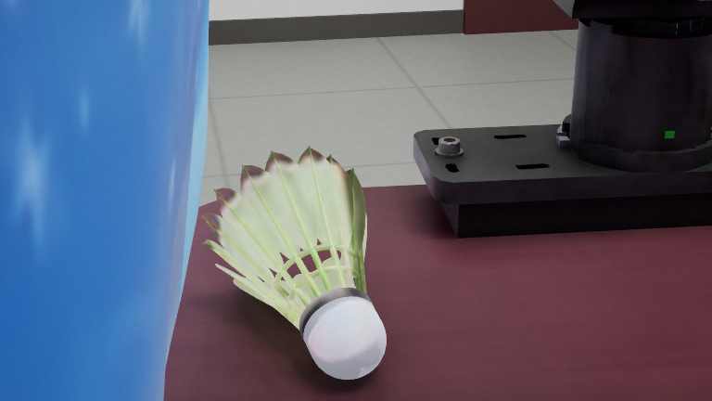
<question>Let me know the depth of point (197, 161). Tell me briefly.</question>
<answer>Roughly 38.1cm from the viewpoint.</answer>
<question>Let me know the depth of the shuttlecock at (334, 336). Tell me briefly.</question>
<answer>Roughly 36.3cm from the viewpoint.</answer>
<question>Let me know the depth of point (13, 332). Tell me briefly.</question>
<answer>Roughly 16.2cm from the viewpoint.</answer>
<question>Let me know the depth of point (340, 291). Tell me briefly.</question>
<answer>Roughly 37.5cm from the viewpoint.</answer>
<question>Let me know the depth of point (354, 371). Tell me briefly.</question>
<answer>Roughly 36.6cm from the viewpoint.</answer>
